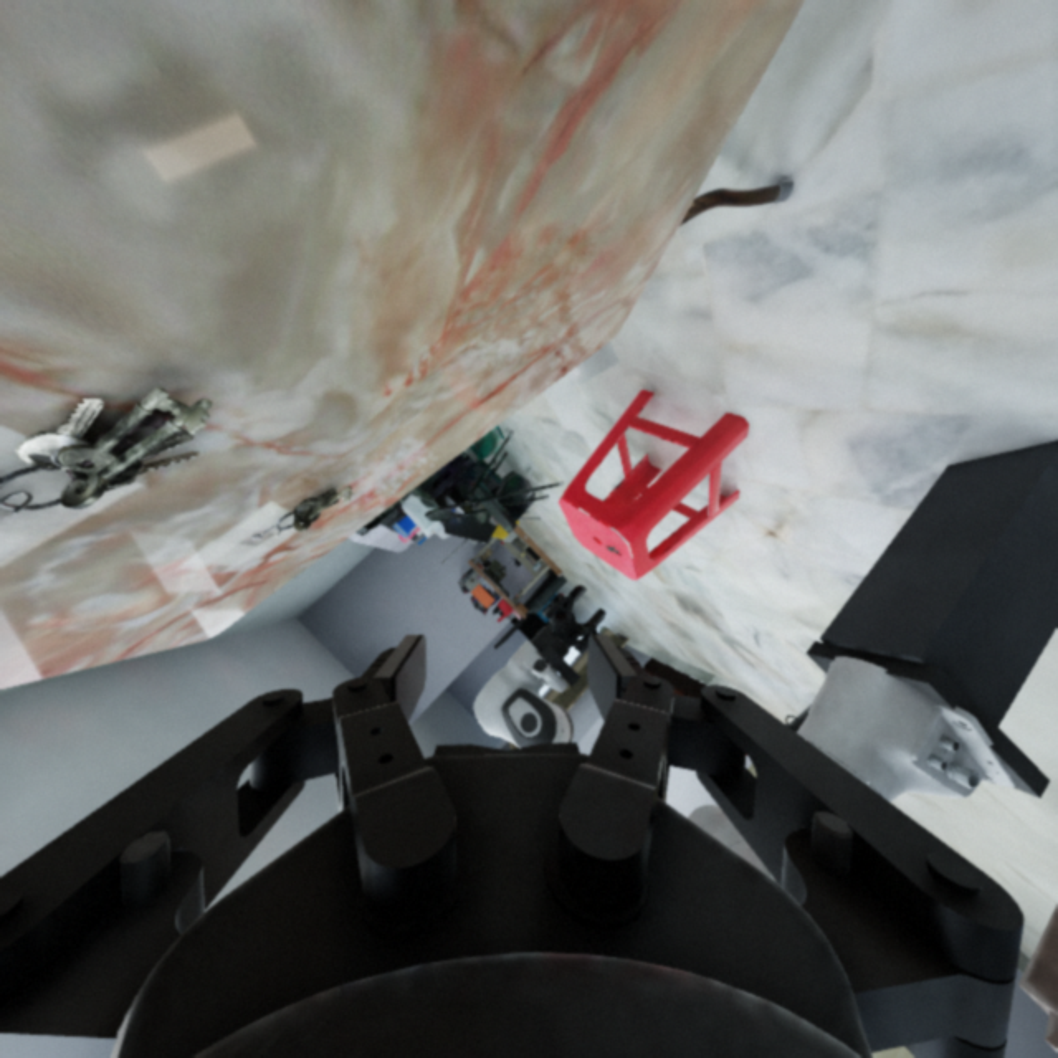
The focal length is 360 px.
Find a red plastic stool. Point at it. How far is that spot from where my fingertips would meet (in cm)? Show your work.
Where the fingertips would meet: at (507, 661), depth ≈ 14.5 cm
Red plastic stool: at (726, 430), depth ≈ 94.1 cm
Ahead = object depth − fingertip depth = 94.1 − 14.5 = 79.6 cm
Right of the fingertips ≈ 52.3 cm
Down from the fingertips ≈ -30.8 cm
Distance = √(ahead² + right² + down²) = √(79.6² + 52.3² + (-30.8)²) = 100.1 cm
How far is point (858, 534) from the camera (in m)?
0.94
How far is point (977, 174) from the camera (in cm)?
44.1
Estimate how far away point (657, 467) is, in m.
1.40
